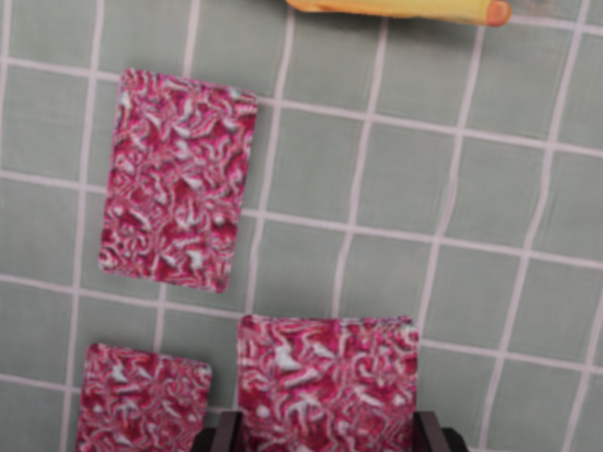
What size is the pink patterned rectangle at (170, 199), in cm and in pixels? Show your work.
Real size ≈ 8.6 cm
Endpoints: (157, 281), (190, 80)
Apparent size = sqrt((190 - 157)^2 + (281 - 80)^2) = 204 px
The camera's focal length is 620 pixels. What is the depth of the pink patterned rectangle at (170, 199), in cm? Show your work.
Distance = focal length * real size / apparent size = 620 * 8.6 / 204 = 26.1 cm
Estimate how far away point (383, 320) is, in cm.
18.4
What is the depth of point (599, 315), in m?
0.27
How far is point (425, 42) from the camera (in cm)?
25.1
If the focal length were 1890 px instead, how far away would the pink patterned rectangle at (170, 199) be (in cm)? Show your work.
Distance = focal length * real size / apparent size = 1890 * 8.6 / 204 = 79.7 cm
